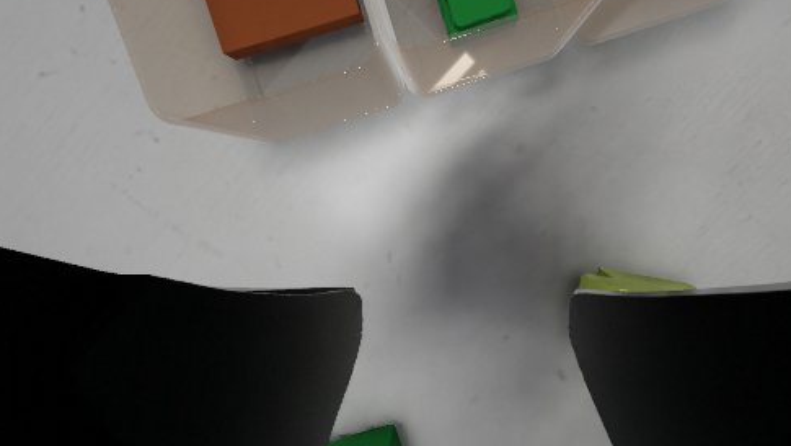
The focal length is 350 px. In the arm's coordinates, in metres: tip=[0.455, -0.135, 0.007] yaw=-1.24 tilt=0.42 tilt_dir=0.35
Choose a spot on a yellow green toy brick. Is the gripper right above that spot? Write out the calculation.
Yellow green toy brick: at (612, 275)
Going straight down, the gripper lands at: (455, 229)
Offset right in the image ≈ 0.076 m
Offset up in the image ≈ -0.021 m
Image right, in the arm's axes = (cos(yaw), sin(yaw)) = (cos(-1.24), sin(-1.24)) = (0.325, -0.946)
Image up, in the arm's axes = (-sin(yaw), cos(yaw)) = (0.946, 0.325)
Move = offset right × image right + offset up × image up = 0.076 × (0.325, -0.946) + (-0.021) × (0.946, 0.325) = (0.005, -0.079) m
Goal = tip + move = (0.455, -0.135) + (0.005, -0.079) = (0.460, -0.214) m
Length of the move = √(0.005² + (-0.079)²) = 0.079 m
Lined up (within 0.02 m)? 0.079 ≥ 0.02, so no
